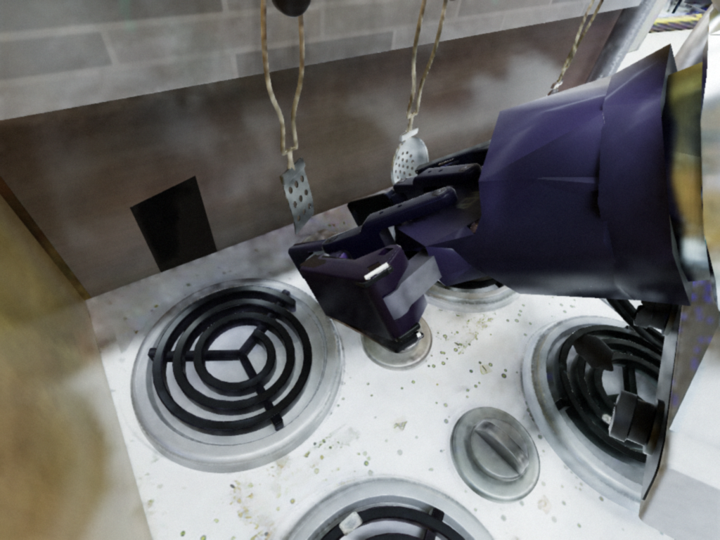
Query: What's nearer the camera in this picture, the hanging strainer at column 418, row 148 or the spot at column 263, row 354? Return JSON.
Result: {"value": "spot at column 263, row 354"}
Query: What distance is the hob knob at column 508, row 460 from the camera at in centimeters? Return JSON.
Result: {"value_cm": 21.4}
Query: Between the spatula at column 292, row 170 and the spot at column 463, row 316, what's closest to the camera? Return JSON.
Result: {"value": "spatula at column 292, row 170"}
